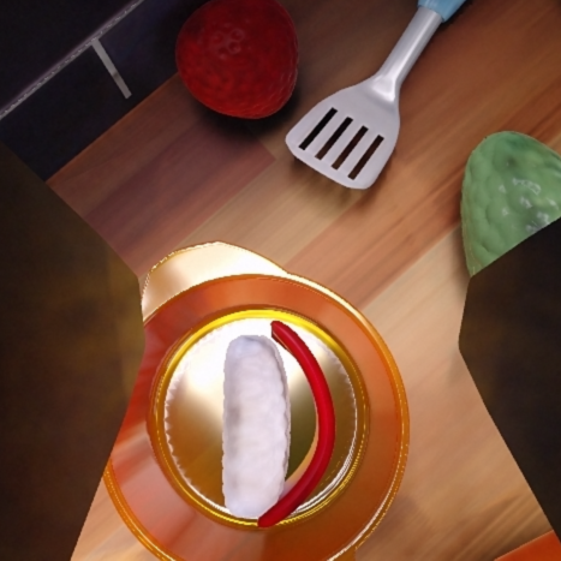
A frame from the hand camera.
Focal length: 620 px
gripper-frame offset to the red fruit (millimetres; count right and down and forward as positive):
-14, -17, +118
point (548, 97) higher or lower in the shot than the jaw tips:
higher
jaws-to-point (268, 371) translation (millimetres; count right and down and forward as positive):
-4, +61, +65
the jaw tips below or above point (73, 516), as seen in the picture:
above
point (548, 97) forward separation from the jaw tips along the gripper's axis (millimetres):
146
